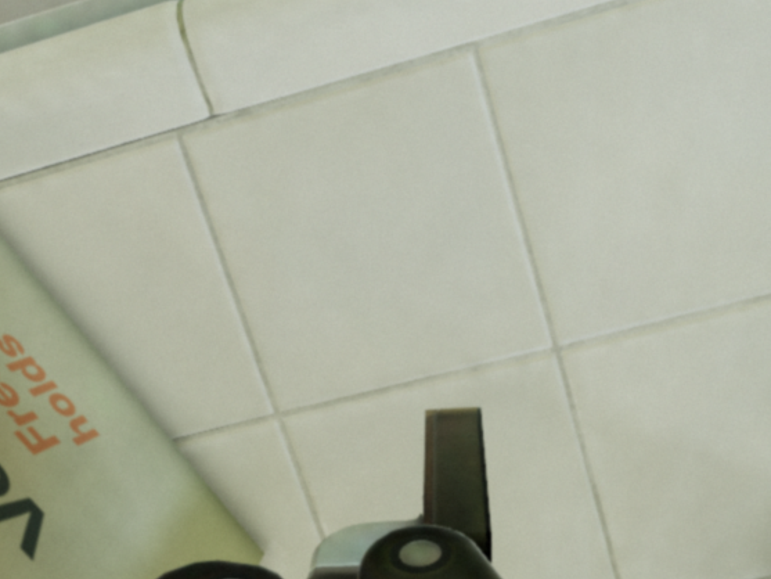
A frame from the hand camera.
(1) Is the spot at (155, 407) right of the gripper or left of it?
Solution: left
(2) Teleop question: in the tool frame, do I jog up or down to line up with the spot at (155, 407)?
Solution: down
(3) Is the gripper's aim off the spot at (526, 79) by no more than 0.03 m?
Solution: yes
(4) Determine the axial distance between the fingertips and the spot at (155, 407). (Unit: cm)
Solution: 29.7 cm
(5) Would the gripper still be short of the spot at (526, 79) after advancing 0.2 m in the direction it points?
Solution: yes
